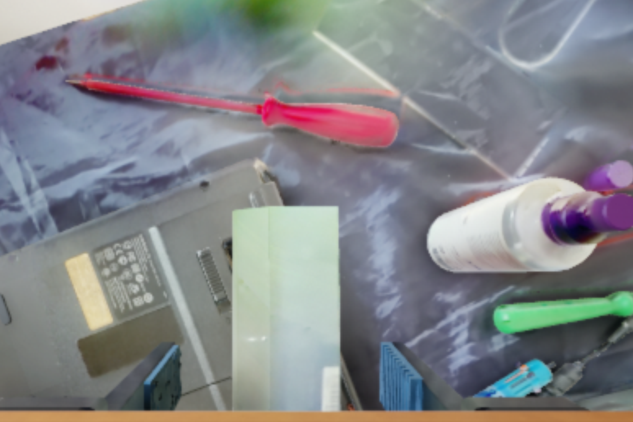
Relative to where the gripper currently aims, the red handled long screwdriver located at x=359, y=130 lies 5.8 centimetres right and 12.5 centimetres up.
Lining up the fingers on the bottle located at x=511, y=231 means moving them 11.5 centimetres right and 5.4 centimetres up.
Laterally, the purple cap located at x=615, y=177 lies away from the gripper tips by 25.1 centimetres right.
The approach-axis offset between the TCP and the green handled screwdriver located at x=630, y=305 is 15.3 centimetres.
